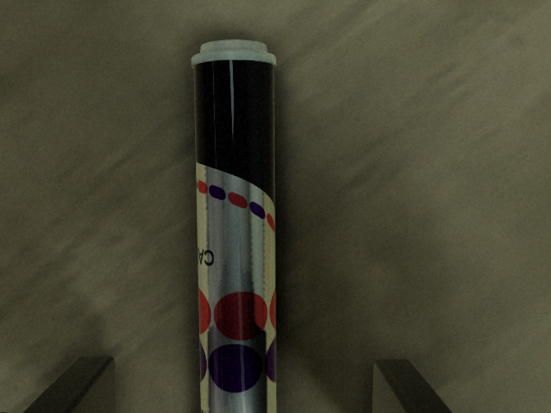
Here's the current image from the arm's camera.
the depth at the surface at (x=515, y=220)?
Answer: 140 mm.
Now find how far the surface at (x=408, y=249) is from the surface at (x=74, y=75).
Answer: 78 mm.
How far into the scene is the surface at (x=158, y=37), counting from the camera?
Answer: 138 mm.
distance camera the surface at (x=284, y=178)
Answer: 139 mm.
